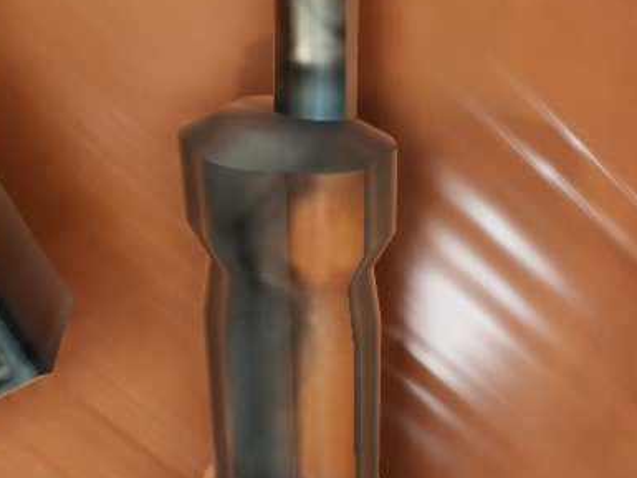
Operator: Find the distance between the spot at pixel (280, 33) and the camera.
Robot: 8.8 centimetres.
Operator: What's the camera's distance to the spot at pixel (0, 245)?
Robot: 9.1 centimetres.
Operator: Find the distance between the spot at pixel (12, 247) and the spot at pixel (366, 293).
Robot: 3.3 centimetres.
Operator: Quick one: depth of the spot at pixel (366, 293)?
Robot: 9.4 centimetres.
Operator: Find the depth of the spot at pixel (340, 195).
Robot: 8.4 centimetres.
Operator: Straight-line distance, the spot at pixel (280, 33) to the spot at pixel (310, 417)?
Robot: 3.5 centimetres.
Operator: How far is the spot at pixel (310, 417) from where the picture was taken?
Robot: 9.4 centimetres.
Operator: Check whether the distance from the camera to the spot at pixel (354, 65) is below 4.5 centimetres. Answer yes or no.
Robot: No.
